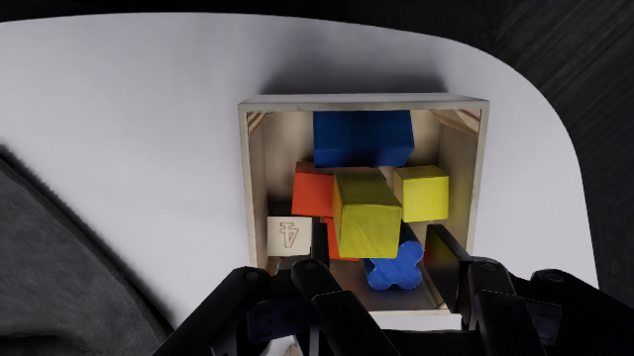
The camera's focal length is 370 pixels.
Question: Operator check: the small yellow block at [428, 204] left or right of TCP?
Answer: Hmm, right.

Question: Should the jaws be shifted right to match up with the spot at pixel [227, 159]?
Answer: no

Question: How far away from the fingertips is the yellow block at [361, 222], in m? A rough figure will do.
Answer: Roughly 0.01 m.

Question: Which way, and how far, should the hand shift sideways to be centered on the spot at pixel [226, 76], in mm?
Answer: That's 86 mm left.

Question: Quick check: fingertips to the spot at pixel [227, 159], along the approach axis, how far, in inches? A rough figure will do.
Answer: About 4 in along the axis.

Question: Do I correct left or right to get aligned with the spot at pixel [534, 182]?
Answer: right

